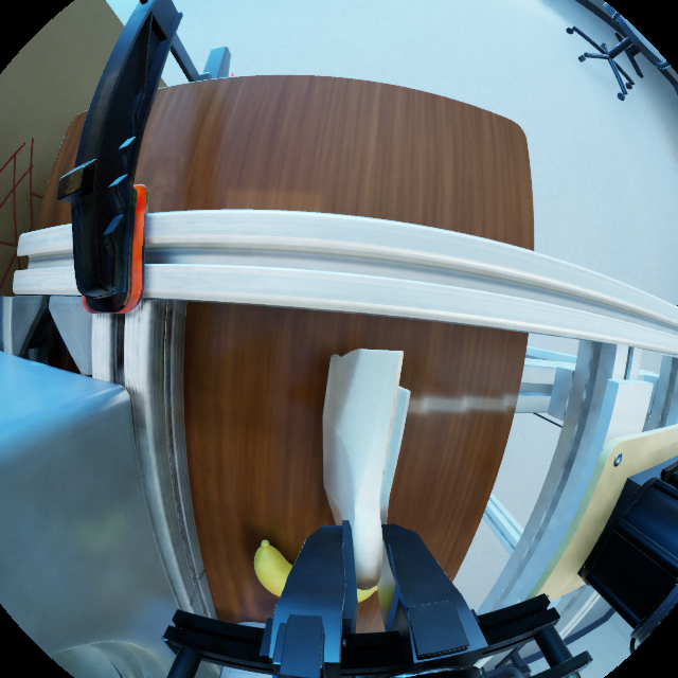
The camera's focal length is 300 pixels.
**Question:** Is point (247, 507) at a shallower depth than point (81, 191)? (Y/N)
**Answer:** N.

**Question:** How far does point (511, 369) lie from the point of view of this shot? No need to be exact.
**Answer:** 6 inches.

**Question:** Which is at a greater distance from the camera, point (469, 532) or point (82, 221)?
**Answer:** Point (469, 532).

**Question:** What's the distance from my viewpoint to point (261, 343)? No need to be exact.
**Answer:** 6 inches.

